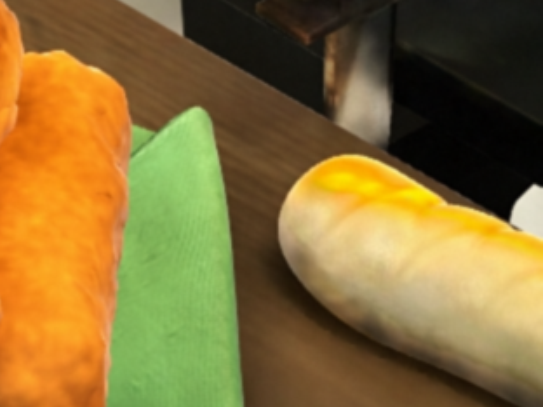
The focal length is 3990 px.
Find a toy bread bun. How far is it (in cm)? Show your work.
Pixel: (472, 289)
Endpoints: (394, 349), (461, 207)
Size in the image = √((461 - 394)² + (349 - 207)²) = 157 px
Physical size ≈ 3.1 cm
Depth = focal length · physical size / size in the image = 3990 · 3.1 / 157 = 78.8 cm
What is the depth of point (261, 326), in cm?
80.5
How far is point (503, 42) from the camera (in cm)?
86.0
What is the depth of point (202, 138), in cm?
83.3
